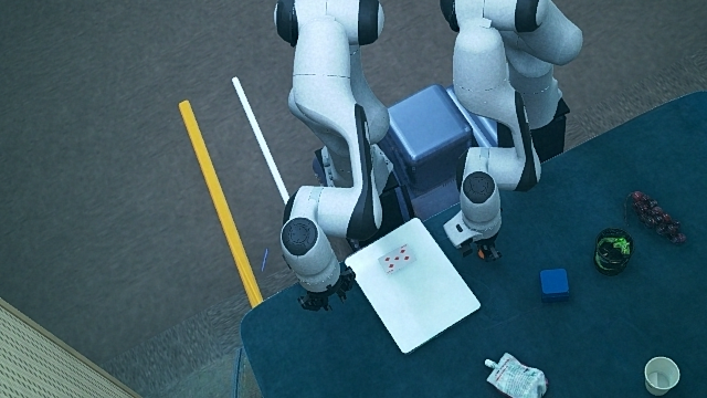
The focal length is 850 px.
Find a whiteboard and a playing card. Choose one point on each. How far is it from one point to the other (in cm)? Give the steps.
Whiteboard: at (431, 284), depth: about 211.2 cm
Playing card: at (403, 252), depth: about 216.0 cm
Offset in the image plane: about 10.1 cm
Depth offset = 216.0 - 211.2 = 4.8 cm
Total distance = sqrt(offset in the image plane^2 + depth offset^2) = sqrt(10.1^2 + 4.8^2) = 11.2 cm
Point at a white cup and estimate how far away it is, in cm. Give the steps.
Location: (657, 378)
Edges: (662, 357), (662, 394)
Size in pixels = 394 - 357 = 37 px
Actual size: about 8.1 cm
Distance = focal length * actual size / size in pixels = 850 * 8.1 / 37 = 186.1 cm
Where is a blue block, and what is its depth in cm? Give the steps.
Location: (548, 284)
Edges: (552, 269), (555, 302)
Size in pixels = sqrt((555 - 552)^2 + (302 - 269)^2) = 33 px
Actual size: about 8.0 cm
Distance = focal length * actual size / size in pixels = 850 * 8.0 / 33 = 206.1 cm
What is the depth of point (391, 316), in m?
2.090
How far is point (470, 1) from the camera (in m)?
1.690
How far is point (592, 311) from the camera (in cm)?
201.4
